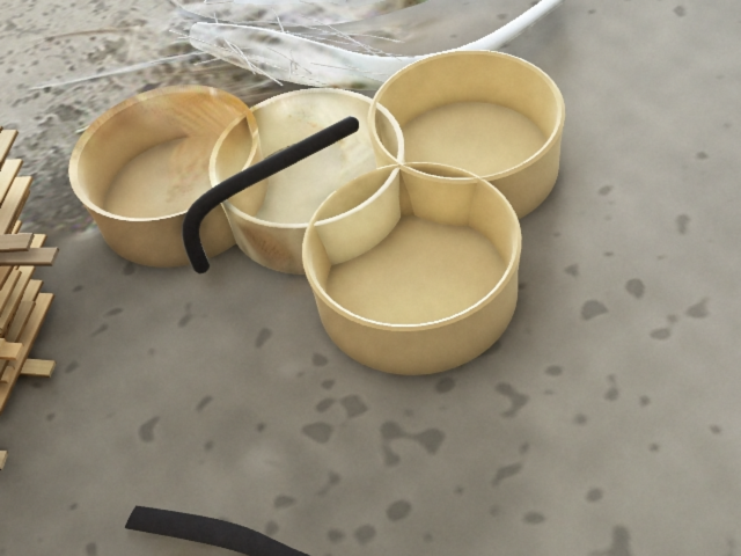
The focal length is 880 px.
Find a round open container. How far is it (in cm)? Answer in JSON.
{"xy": [466, 273], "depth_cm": 69.7}
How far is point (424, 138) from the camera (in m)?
0.797
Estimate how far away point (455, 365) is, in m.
0.653
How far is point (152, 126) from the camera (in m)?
0.817
